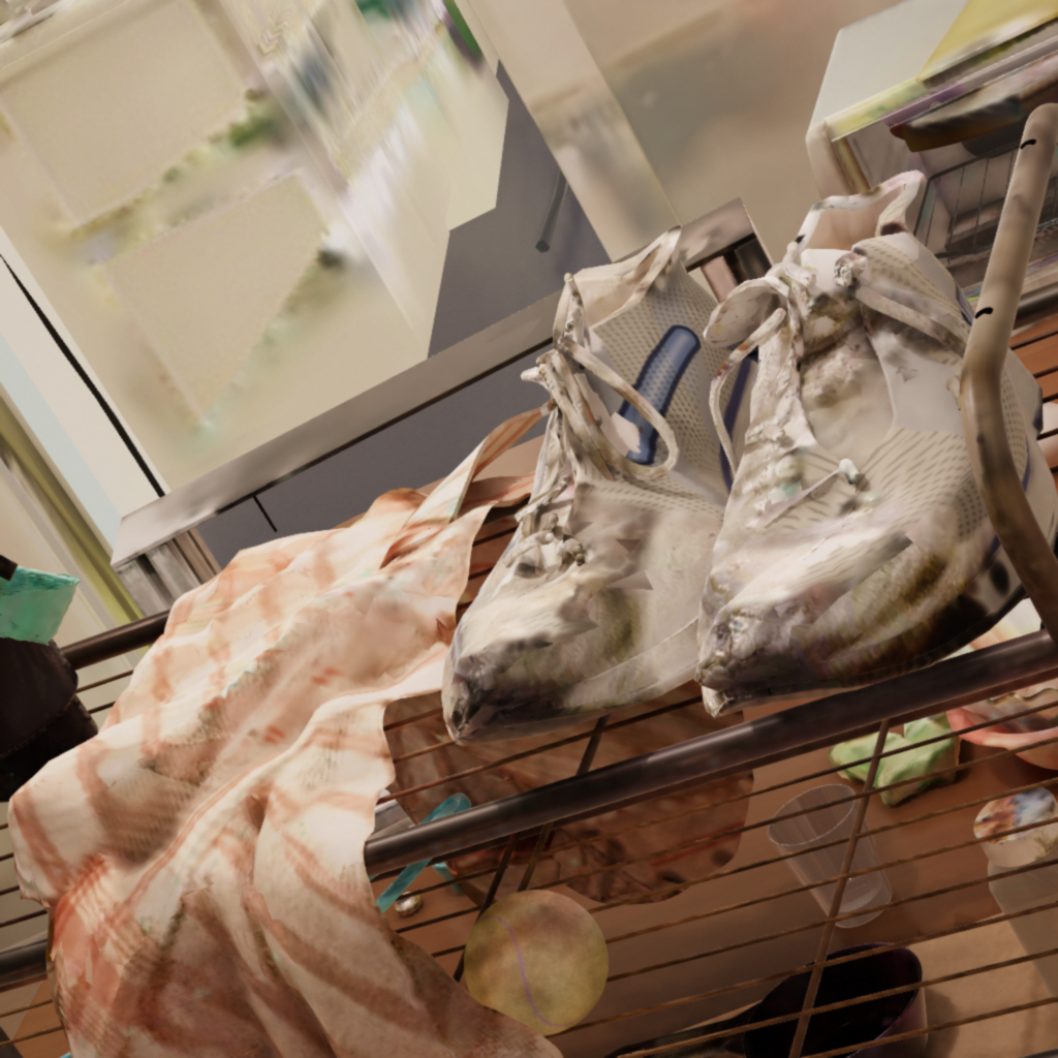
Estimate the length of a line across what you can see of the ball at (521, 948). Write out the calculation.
Physical size ≈ 6.4 cm
Opposite edges: (474, 924), (603, 991)
Size in the image = sqrt((603 - 474)^2 + (991 - 924)^2) = 145 px
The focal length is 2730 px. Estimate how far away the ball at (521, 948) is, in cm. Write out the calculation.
Distance from the camera = focal length * physical size / size in the image = 2730 * 6.4 / 145 = 120.5 cm
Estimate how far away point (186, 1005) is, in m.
1.10
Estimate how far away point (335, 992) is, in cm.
105.8
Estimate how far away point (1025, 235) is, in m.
1.00
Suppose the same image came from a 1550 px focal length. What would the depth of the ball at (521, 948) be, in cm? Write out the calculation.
Distance from the camera = focal length * physical size / size in the image = 1550 * 6.4 / 145 = 68.4 cm
